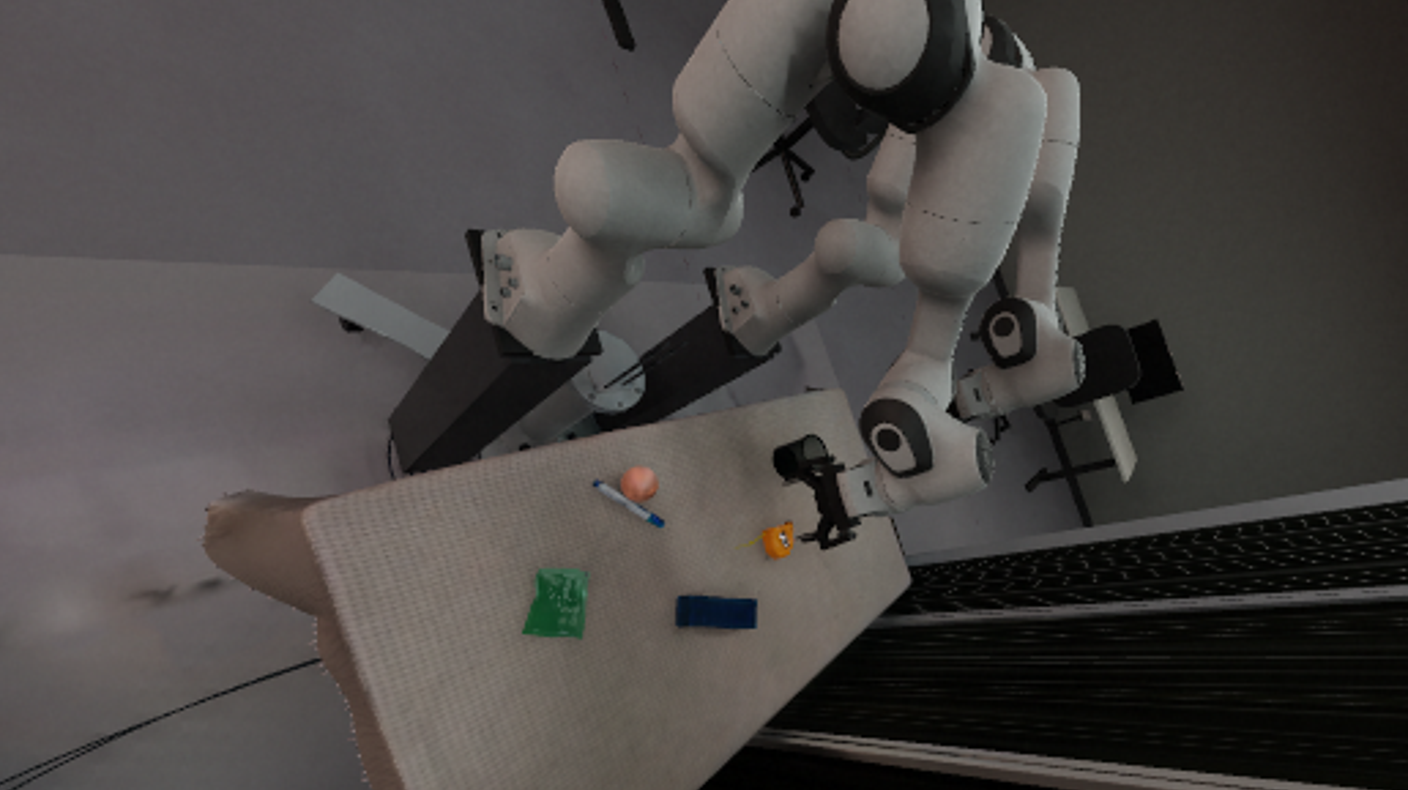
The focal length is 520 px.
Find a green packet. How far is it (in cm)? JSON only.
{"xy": [567, 610], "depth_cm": 76.7}
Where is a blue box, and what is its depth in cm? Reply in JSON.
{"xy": [728, 608], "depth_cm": 93.5}
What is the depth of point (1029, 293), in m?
0.908
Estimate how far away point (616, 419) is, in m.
1.532
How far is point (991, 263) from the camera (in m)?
0.505
